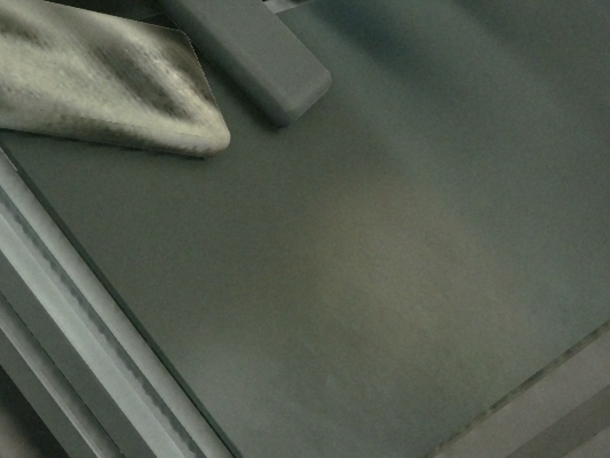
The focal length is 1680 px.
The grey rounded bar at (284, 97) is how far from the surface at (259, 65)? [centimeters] 1.6 cm.
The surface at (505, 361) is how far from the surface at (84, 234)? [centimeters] 20.2 cm.
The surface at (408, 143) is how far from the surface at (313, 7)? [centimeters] 7.4 cm.
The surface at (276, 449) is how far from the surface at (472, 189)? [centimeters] 22.4 cm.
